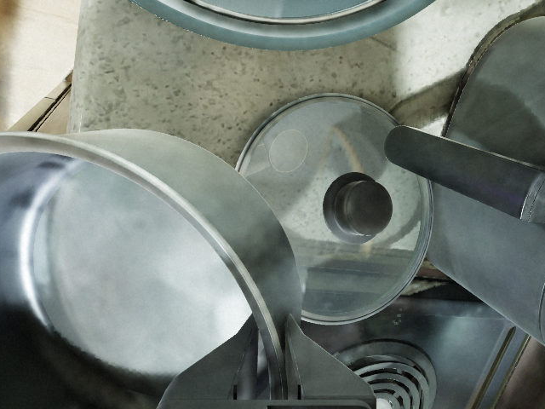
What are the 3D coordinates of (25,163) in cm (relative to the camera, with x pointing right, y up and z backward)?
(-12.5, 2.1, -22.9)

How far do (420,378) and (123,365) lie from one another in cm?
30.4

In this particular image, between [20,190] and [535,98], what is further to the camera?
[535,98]

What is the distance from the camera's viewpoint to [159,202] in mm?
249

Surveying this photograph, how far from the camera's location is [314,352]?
157 mm

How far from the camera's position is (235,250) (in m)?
0.165

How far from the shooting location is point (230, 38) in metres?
0.220

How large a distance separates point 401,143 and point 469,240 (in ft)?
0.339

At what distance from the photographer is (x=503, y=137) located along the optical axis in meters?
0.349

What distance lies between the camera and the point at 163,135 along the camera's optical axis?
0.739ft

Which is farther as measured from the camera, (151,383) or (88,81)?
(88,81)

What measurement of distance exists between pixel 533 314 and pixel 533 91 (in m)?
0.166

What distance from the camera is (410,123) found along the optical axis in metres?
0.413

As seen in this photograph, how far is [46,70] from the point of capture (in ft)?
3.503

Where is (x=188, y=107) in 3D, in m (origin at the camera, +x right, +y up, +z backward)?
(-0.065, 0.075, -0.350)

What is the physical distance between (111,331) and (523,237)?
0.294 metres

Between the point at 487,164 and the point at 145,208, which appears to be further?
the point at 487,164

